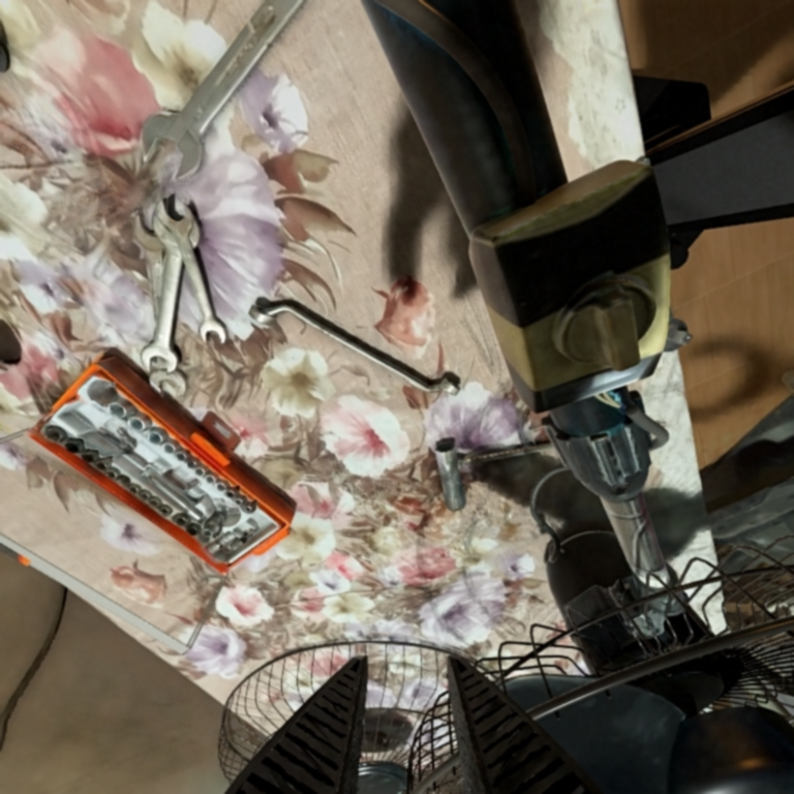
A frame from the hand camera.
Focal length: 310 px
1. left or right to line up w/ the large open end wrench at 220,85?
Easy: left.
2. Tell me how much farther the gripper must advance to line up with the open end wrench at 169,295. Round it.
Around 19 centimeters to go.
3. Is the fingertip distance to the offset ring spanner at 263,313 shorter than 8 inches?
no
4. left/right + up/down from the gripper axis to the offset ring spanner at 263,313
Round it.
It's 12 centimeters left and 14 centimeters up in the gripper's frame.
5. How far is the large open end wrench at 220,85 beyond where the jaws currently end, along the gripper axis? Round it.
That'd be 16 centimeters.
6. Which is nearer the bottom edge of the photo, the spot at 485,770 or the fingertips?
The spot at 485,770 is closer to the bottom edge than the fingertips.
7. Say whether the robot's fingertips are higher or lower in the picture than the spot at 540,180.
In the picture, the robot's fingertips appear lower than the spot at 540,180.
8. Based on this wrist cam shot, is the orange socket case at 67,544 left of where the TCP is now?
yes
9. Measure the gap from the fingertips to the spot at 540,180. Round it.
About 17 centimeters straight-line.
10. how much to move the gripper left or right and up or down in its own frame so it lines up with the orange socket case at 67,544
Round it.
Move 29 centimeters left and 6 centimeters down.
